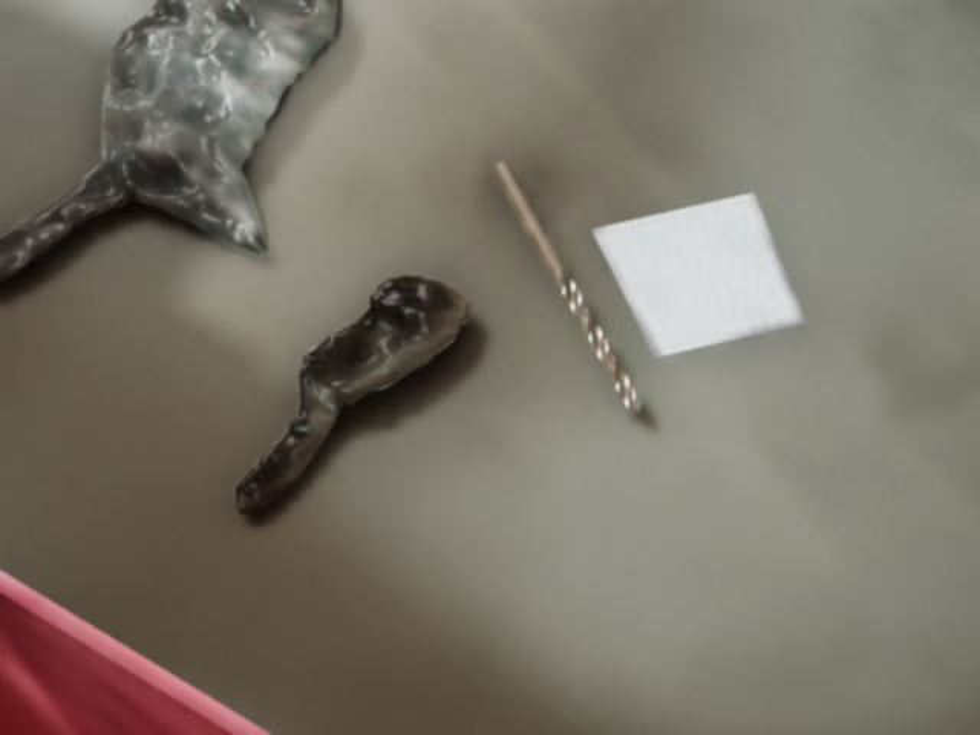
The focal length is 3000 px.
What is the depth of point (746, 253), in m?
0.562
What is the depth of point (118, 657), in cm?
33.8
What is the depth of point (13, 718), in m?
0.370
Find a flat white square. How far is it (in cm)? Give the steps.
Location: (740, 282)
Endpoints: (623, 293), (780, 257)
Size in the image = √((780 − 623)² + (293 − 257)²) = 161 px
Real size ≈ 3.1 cm
Distance from the camera = focal length × real size / size in the image = 3000 × 3.1 / 161 = 57.8 cm
